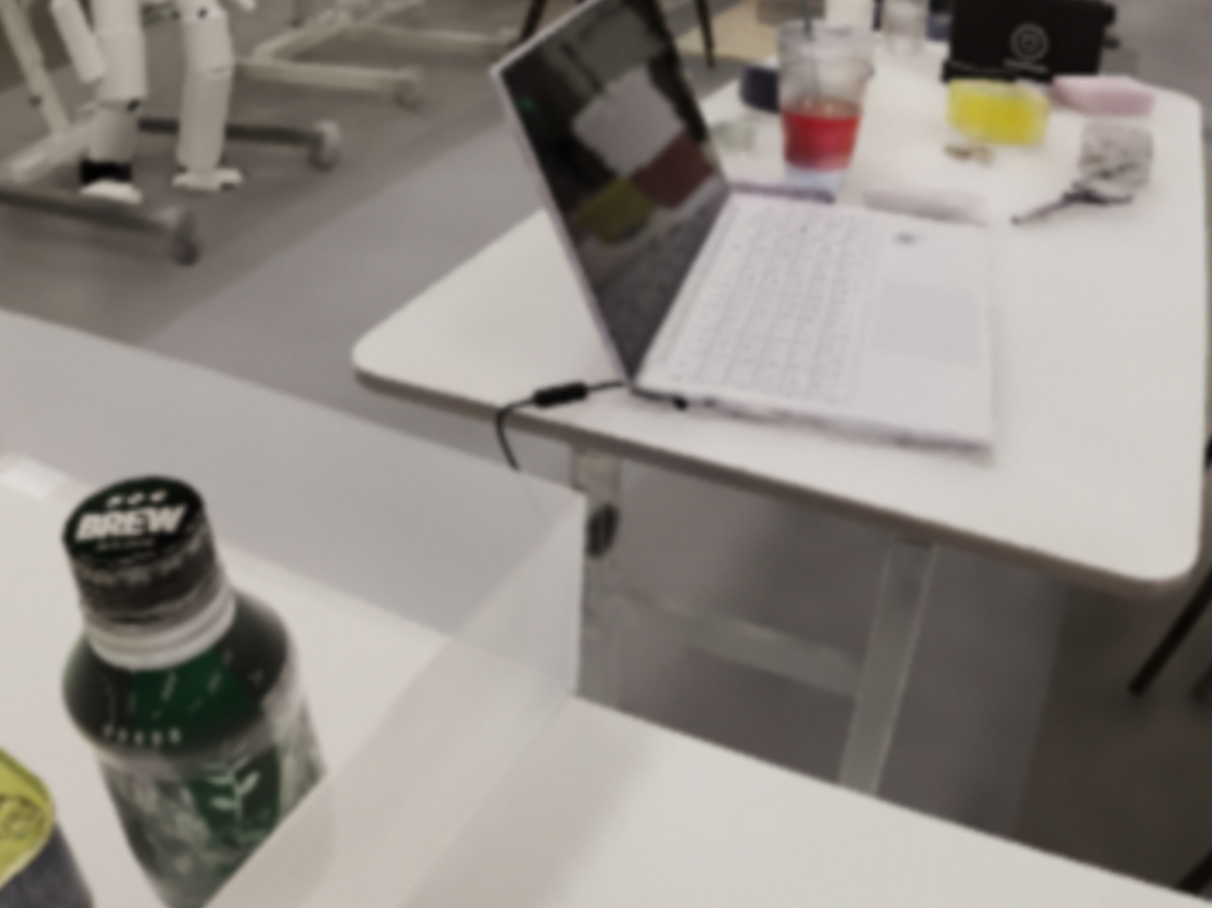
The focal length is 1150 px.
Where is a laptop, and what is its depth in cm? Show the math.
Pixel: (616, 195)
Opposite edges: (490, 67), (990, 451)
Apparent size = sqrt((990 - 490)**2 + (451 - 67)**2) = 630 px
Actual size ~ 39.0 cm
Depth = focal length * actual size / apparent size = 1150 * 39.0 / 630 = 71.2 cm
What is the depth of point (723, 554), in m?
1.697
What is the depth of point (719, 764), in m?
0.375
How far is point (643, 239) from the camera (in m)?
0.808
